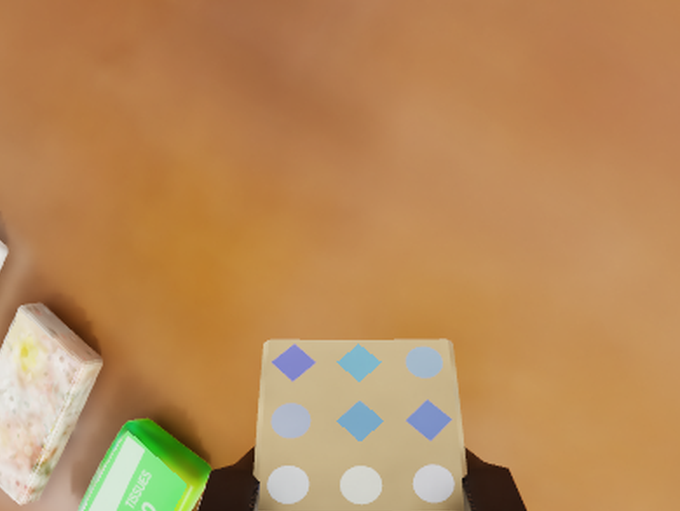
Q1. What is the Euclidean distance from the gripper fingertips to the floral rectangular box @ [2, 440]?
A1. around 229 millimetres

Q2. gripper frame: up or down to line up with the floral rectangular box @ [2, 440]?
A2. down

